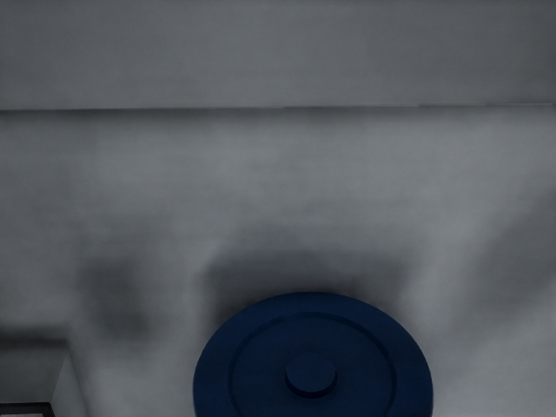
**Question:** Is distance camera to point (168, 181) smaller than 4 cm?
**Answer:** No

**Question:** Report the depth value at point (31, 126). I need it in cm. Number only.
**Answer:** 7.7

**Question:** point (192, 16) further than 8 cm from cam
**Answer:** No

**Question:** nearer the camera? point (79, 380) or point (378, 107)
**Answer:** point (378, 107)

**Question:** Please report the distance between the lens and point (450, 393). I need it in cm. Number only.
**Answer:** 11.4

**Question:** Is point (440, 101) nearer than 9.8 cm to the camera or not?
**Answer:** Yes

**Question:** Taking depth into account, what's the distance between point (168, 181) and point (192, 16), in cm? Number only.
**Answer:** 3.1

